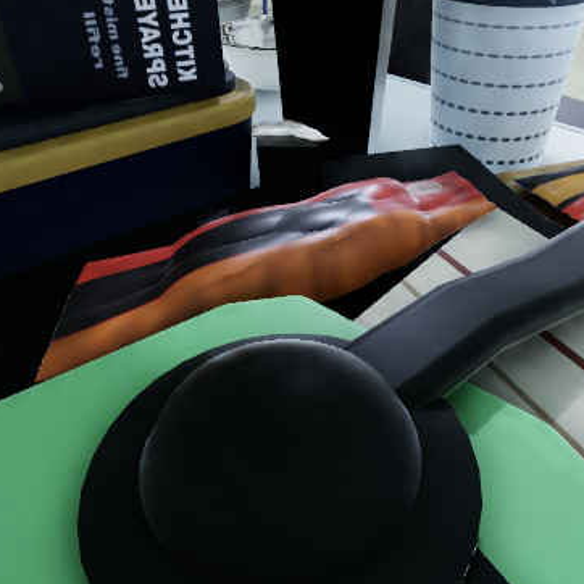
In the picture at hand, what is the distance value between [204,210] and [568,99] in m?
1.02

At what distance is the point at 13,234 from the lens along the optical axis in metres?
0.26

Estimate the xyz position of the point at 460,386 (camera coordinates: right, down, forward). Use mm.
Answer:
(45, 25, 152)

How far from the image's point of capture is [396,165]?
0.32 meters

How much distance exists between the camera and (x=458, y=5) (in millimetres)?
307

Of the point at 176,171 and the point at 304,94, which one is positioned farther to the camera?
the point at 304,94

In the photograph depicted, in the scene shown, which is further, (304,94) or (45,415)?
(304,94)

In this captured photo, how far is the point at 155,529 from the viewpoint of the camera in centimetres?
11.2

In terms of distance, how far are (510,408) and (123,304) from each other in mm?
124

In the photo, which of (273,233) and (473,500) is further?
(273,233)

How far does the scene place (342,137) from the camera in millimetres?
364

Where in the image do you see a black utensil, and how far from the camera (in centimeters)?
(275, 475), 10.6 centimeters

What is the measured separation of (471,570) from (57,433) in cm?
10.0

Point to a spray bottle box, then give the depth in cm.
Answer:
[107,8], 25.0 cm

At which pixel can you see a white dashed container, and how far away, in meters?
(476, 81), 0.324 meters

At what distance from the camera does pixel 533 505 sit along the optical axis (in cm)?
12.5

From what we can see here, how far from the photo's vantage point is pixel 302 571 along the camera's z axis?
102 millimetres

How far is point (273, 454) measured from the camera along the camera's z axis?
0.359 ft

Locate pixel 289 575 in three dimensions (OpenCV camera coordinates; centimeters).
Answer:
(0.0, 4.9, 10.2)

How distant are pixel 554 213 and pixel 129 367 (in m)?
0.24
